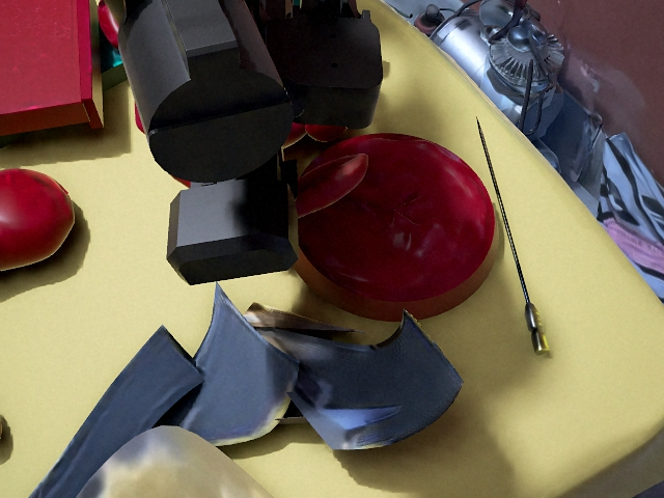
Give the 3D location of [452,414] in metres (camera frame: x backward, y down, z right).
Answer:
(-0.536, 0.098, 0.072)

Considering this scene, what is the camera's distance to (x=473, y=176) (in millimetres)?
611

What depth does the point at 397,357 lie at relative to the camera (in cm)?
52.5

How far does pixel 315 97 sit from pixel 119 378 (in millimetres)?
214

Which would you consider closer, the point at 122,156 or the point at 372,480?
the point at 372,480

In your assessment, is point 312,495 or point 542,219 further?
point 542,219

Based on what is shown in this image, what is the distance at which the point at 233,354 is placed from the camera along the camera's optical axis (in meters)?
0.531

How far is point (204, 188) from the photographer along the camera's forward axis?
0.446 meters

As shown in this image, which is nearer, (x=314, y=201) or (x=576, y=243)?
(x=314, y=201)

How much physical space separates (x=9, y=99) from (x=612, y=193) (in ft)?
3.365

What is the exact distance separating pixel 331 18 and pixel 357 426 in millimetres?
218

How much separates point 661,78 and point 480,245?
82.7 cm

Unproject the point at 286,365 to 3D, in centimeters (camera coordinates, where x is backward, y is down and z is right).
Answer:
(-52.3, 6.7, -2.6)

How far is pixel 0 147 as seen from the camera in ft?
2.055

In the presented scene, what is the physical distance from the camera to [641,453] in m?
0.548

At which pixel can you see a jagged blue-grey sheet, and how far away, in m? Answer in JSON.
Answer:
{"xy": [330, 391], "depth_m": 0.516}

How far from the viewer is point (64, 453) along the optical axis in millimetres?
512

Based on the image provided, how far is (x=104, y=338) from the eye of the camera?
553 millimetres
